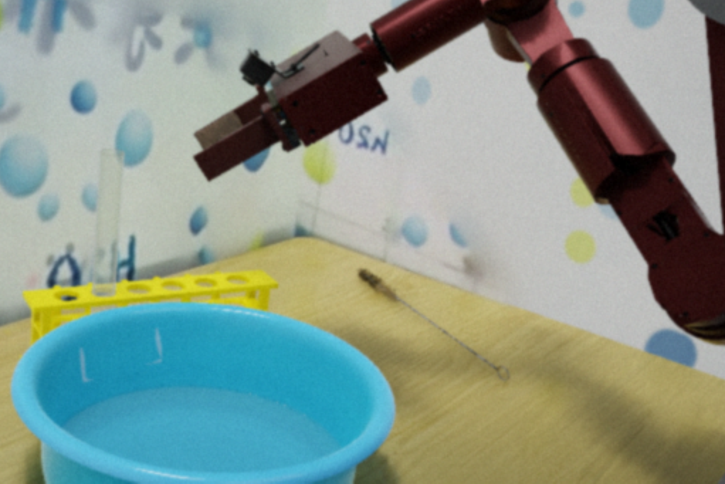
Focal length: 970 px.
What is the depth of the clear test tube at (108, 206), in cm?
81.8
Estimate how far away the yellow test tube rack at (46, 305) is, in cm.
85.6
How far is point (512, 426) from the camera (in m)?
0.86
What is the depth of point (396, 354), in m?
0.97
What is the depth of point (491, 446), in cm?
81.8
